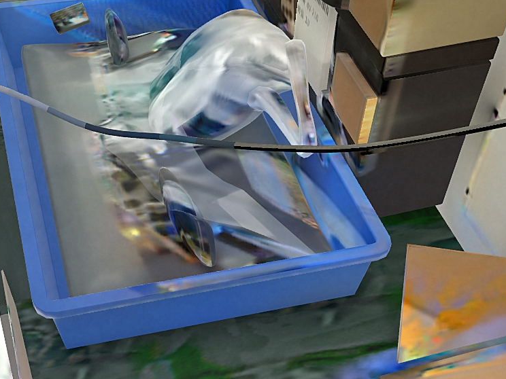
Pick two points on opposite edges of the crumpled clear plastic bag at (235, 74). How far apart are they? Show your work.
Actual span ≈ 13.1 cm
Opposite edges: (232, 133), (240, 8)
Span in pixels = sqrt((240 - 232)^2 + (133 - 8)^2) = 125 px
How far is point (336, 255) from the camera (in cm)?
62.9
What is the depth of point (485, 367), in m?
0.647
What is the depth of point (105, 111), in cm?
78.6
